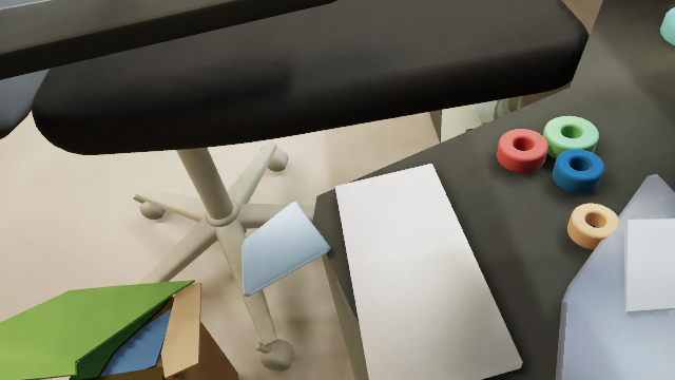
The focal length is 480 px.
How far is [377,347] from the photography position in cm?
27.7

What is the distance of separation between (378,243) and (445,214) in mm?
52

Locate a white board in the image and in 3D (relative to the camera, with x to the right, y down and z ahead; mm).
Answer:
(431, 328), at (55, 80, 280)

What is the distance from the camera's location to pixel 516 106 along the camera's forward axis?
2.531 feet

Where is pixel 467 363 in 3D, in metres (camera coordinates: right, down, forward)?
(0.071, 0.095, 0.264)

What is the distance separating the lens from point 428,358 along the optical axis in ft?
0.881

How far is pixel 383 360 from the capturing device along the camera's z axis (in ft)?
0.890

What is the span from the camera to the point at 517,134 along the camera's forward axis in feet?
1.203

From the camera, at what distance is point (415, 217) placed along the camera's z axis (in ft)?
1.102

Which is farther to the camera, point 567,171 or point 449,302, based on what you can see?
point 567,171

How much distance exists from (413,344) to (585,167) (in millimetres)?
184

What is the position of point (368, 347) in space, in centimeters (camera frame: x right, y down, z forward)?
(1.8, 9.1, 27.7)

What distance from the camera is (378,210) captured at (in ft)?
1.131

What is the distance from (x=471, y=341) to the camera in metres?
0.272

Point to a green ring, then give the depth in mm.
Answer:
(578, 134), 367 mm

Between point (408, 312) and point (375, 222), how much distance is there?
0.073m

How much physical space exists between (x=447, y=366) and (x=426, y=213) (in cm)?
10.8

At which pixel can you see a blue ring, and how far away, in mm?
(581, 166), 348 mm

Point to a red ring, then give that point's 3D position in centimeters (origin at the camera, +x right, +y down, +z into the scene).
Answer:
(510, 150), at (12.8, -2.9, 35.6)

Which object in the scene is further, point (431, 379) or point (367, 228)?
point (367, 228)
